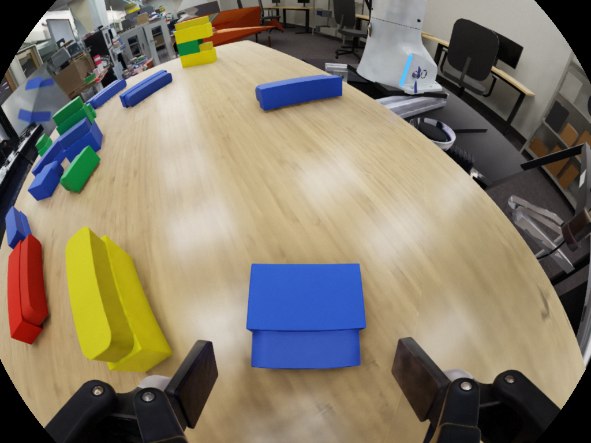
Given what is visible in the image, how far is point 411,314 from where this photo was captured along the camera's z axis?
13.6 cm

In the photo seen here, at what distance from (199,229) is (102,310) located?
0.11 meters

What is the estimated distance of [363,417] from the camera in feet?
0.32

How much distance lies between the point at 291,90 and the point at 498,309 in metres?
0.35

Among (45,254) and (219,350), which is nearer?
(219,350)

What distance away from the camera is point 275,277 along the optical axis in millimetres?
122

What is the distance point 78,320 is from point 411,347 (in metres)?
0.17

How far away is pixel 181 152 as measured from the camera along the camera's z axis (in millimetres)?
236

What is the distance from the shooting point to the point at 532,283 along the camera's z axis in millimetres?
136

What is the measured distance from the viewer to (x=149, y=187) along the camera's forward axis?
8.09 inches

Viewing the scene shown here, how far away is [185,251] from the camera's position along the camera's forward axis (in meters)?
0.17

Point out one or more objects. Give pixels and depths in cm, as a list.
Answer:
- green block (72, 115): 20.6 cm
- yellow block (120, 312): 9.5 cm
- short blue block (317, 330): 10.6 cm

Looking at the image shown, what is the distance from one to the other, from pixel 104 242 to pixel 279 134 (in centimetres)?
21.1

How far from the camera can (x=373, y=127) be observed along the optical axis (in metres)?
0.26

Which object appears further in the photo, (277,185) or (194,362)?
(277,185)

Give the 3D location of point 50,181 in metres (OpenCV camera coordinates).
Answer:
(-0.401, -0.065, 0.204)

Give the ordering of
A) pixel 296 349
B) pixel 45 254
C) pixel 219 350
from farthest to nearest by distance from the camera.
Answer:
pixel 45 254 > pixel 219 350 > pixel 296 349

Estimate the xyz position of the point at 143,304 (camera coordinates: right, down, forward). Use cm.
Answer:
(-11.0, 6.0, 13.0)
